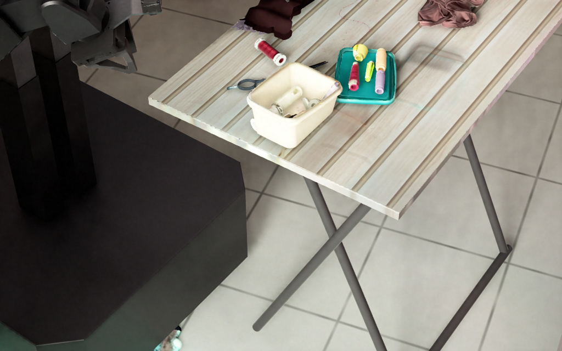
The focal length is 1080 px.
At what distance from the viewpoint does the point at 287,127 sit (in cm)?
155.5

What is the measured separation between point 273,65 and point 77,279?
0.633m

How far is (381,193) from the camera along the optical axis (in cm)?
152.0

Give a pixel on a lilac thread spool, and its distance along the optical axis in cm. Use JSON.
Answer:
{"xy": [380, 90], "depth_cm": 166.2}

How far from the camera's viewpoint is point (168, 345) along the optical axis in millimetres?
2254

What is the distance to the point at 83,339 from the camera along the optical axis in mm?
1968

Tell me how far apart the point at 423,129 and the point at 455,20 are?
27.5 centimetres

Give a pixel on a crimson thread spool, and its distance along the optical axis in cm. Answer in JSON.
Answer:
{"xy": [355, 70], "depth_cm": 168.1}

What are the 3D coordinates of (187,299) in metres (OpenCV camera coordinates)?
(-0.193, 0.257, 2.239)

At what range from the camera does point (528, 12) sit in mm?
1834

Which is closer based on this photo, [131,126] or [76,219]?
[76,219]

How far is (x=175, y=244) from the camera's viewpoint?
213.6cm

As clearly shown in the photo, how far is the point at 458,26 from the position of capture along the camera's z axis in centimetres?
179.8

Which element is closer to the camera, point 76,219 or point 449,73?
point 449,73

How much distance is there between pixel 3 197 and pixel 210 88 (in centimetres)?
73.7

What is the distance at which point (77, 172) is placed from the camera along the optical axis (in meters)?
2.188

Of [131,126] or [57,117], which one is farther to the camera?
[131,126]

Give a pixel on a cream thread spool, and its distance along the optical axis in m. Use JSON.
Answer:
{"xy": [293, 94], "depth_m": 1.646}

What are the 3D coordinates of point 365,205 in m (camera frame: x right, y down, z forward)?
(0.143, 0.051, 1.819)

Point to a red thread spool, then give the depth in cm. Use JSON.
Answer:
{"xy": [272, 52], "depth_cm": 172.5}

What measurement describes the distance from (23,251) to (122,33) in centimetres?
83.3
